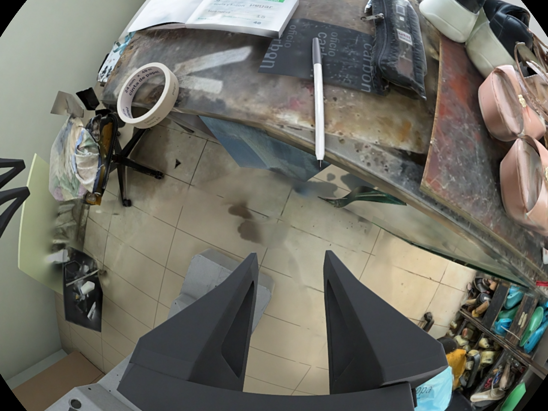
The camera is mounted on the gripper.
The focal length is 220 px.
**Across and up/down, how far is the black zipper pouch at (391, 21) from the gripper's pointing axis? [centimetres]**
Go 13.5 centimetres to the right and 19.7 centimetres up.

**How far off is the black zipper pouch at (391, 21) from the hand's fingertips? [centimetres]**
It's 33.0 centimetres.

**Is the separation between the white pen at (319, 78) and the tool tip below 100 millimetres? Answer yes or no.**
no

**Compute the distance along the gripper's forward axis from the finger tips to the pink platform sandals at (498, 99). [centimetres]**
Approximately 11.7 centimetres.

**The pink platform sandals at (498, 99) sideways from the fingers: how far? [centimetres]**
24.1 centimetres to the right, approximately.

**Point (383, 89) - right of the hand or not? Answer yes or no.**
yes

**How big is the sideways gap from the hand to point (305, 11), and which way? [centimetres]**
Approximately 1.8 centimetres to the right.

